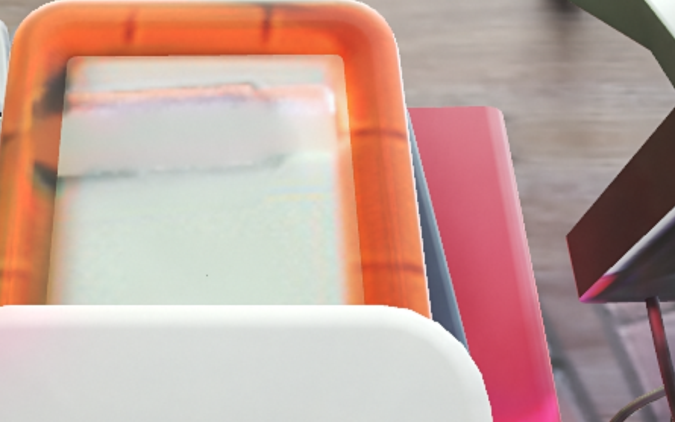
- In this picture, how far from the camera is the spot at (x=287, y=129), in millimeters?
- approx. 162 millimeters
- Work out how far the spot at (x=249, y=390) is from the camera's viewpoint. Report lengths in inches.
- approx. 3.4 inches
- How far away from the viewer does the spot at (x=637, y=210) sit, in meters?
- approx. 0.167 meters
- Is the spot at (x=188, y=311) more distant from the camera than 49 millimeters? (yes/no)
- yes
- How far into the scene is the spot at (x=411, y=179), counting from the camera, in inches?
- approx. 6.3 inches
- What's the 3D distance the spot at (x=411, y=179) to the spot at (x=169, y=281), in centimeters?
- approx. 5.0 centimeters
